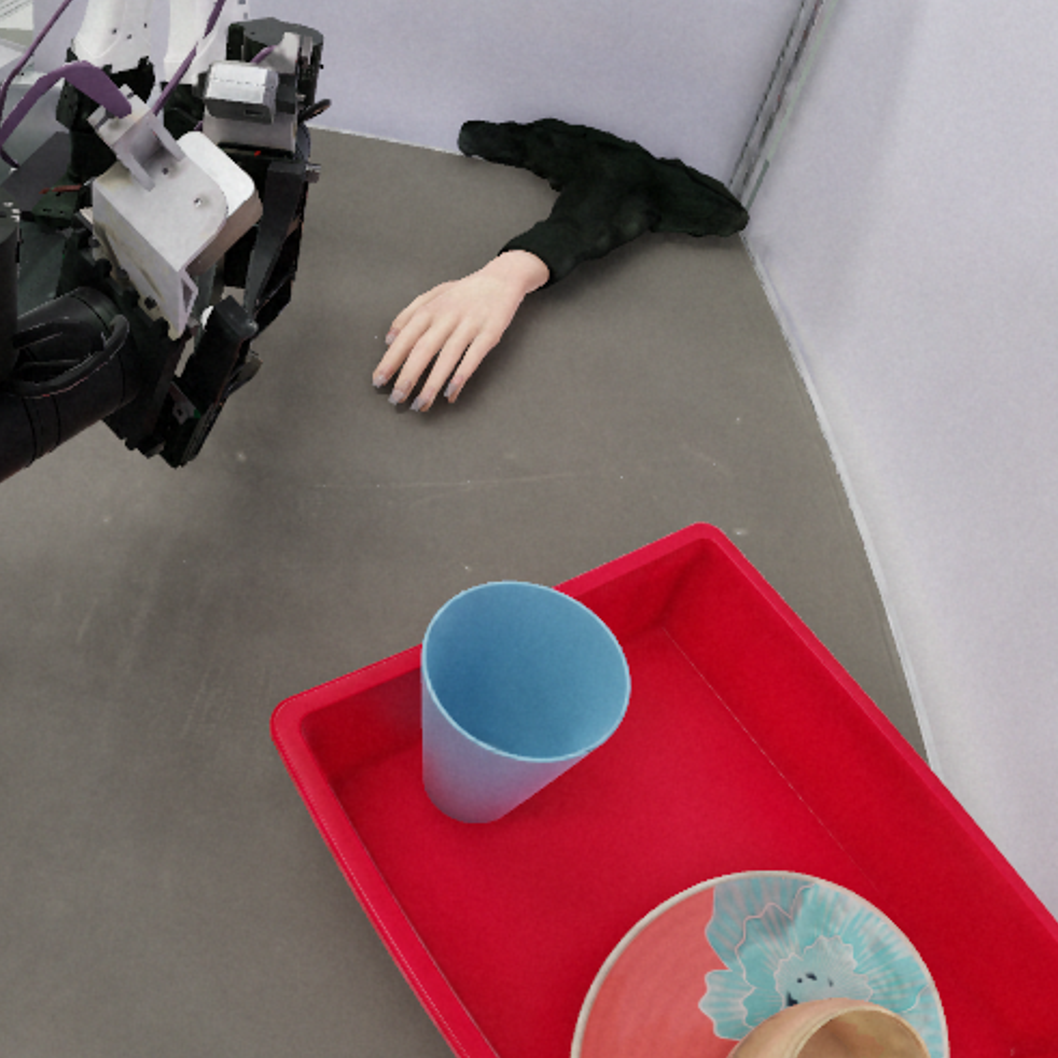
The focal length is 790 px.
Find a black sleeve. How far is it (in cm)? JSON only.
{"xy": [617, 184], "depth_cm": 89.8}
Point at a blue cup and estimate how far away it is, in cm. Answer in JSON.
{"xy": [516, 703], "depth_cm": 39.7}
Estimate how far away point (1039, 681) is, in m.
0.441
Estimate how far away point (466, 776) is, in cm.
32.3
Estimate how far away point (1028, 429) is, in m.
0.506
